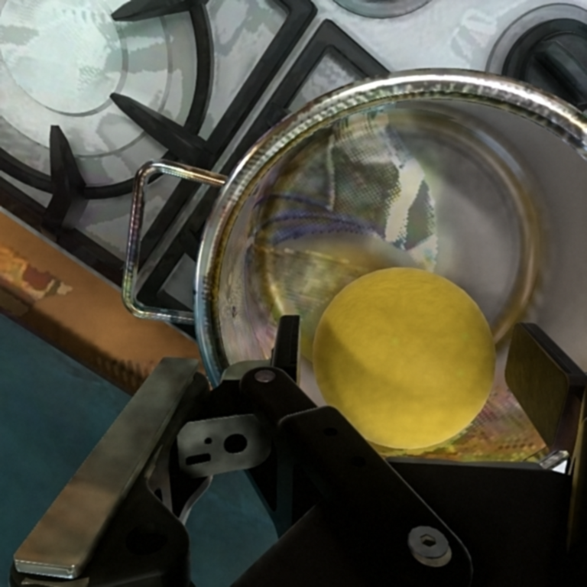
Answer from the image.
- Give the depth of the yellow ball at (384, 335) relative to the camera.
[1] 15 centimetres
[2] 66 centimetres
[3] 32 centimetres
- 1
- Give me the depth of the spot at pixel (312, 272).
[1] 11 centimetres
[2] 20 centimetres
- 2
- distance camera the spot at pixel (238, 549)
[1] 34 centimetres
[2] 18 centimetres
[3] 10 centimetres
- 2
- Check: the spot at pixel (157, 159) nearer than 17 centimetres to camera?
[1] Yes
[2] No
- 1
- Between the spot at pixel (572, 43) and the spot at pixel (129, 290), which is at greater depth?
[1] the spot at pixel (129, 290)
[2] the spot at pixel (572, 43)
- 2
